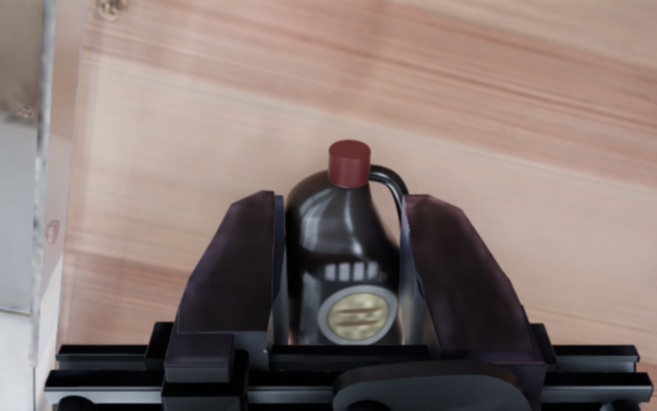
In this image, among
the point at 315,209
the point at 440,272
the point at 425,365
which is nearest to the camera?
the point at 425,365

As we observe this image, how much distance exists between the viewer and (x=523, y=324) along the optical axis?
11.8 centimetres

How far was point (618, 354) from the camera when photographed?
0.12m

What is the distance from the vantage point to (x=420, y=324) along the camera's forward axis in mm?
129

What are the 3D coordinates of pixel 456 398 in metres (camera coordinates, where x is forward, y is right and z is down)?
(0.107, 0.019, 0.029)

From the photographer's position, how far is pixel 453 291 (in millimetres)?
125

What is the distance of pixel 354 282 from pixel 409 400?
0.159ft

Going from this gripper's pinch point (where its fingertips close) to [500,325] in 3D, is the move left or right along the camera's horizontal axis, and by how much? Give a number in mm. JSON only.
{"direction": "right", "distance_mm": 25}

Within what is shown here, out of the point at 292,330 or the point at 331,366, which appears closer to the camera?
the point at 331,366

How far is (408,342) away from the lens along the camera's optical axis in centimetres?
14.3

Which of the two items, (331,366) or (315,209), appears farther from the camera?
(315,209)

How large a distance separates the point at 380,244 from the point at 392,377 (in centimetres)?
5.1

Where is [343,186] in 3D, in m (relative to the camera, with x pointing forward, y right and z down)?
(0.150, 0.003, -0.004)

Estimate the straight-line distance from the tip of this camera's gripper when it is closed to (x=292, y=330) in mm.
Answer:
27

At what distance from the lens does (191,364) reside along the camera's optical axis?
0.366 feet

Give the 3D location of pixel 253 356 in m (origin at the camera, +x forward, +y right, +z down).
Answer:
(0.120, -0.012, 0.025)

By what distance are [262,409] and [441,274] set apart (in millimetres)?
39

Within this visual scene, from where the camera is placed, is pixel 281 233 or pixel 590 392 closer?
pixel 590 392

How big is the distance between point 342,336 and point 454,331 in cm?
5.2

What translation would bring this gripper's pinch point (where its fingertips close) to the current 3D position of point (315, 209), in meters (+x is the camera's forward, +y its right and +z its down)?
(-0.009, -0.006, -0.005)

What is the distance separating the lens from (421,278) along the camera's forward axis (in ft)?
0.42

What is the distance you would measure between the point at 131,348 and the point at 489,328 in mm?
60

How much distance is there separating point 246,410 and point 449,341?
0.112 ft

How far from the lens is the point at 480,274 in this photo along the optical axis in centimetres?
12.9

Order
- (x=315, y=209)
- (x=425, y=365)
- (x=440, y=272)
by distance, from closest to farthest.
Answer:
(x=425, y=365) < (x=440, y=272) < (x=315, y=209)

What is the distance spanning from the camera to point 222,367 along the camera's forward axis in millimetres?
112
